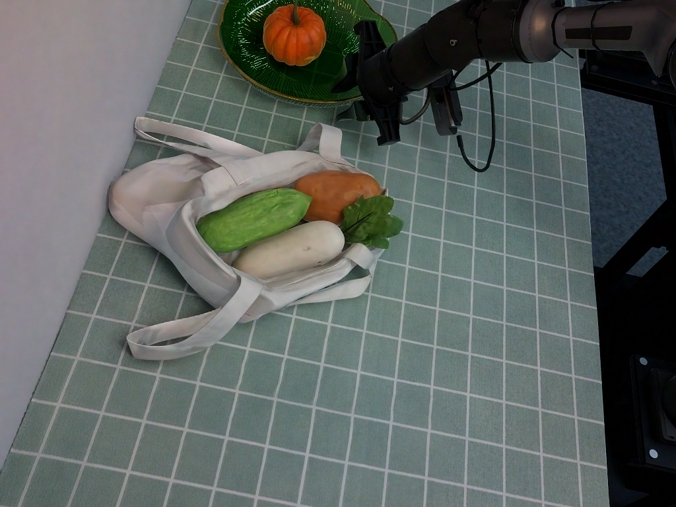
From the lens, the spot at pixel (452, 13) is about 25.3 inches away.
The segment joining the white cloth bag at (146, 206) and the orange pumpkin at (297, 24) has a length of 13.8 inches.
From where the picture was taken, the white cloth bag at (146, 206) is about 28.4 inches away.
